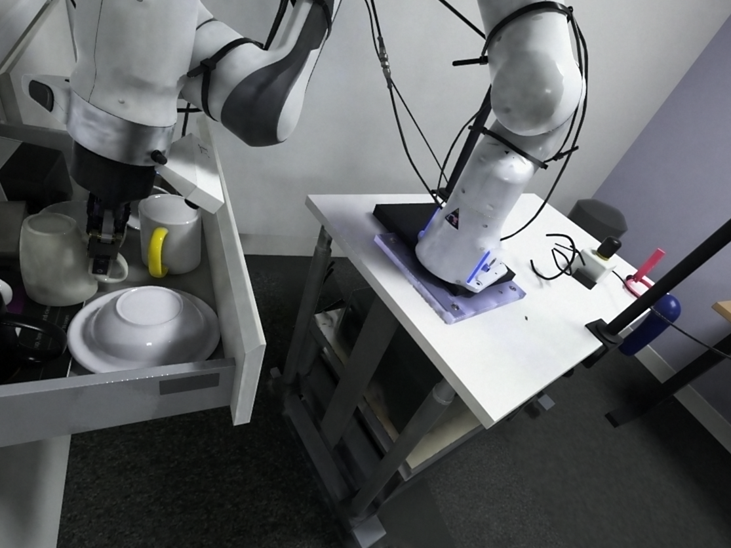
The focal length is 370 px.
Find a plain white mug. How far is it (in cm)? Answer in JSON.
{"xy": [64, 277], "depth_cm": 44.8}
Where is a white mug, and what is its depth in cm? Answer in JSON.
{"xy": [179, 254], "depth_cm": 56.3}
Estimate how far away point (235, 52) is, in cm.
39.1
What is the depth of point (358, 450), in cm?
104.2
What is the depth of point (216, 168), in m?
0.476
